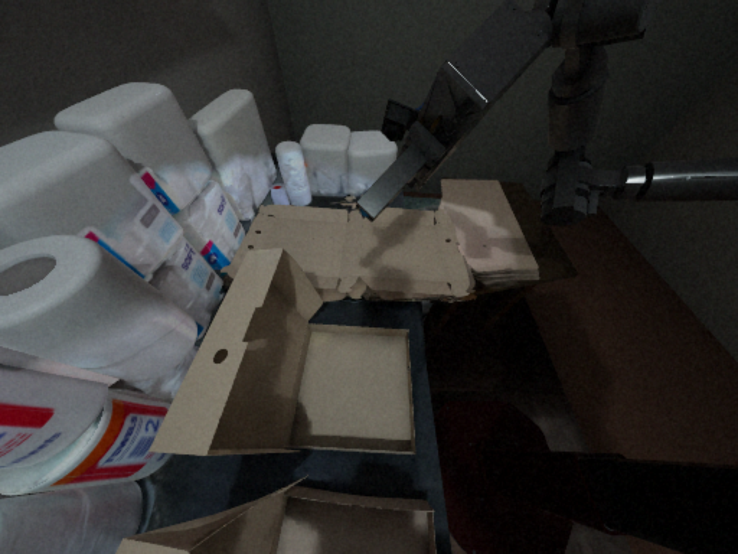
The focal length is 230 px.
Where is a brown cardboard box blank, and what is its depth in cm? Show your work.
Position in the image: (322, 243)
Opposite edges: (240, 245), (460, 253)
Apparent span = √((460 − 240)² + (253 − 245)²) = 220 px
Real span ≈ 64.9 cm
Distance from the camera = focal length × real span ÷ apparent span = 230 × 64.9 ÷ 220 = 67.9 cm
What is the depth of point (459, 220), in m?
1.074
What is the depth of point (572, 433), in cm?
131.5
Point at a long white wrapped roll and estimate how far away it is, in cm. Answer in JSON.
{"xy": [297, 178], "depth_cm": 77.2}
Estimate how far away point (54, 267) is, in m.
0.222
